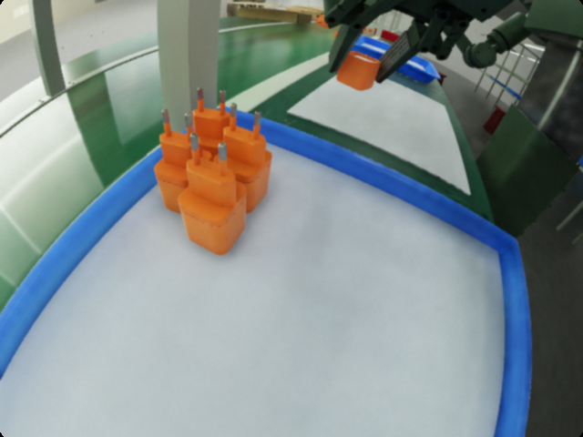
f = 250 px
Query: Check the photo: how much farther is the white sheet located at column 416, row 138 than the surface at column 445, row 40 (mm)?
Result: 200 millimeters.
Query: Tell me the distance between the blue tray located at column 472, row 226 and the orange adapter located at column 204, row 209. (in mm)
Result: 237 millimeters.
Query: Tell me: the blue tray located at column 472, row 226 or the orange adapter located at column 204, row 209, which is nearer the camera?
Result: The orange adapter.
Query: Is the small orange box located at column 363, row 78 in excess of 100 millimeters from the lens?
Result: Yes.
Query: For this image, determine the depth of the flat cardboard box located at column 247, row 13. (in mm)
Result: 1116 millimeters.
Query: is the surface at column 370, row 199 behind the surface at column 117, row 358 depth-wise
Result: Yes.
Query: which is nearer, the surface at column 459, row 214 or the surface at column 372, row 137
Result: The surface at column 459, row 214.
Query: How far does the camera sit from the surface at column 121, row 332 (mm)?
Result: 111 millimeters.
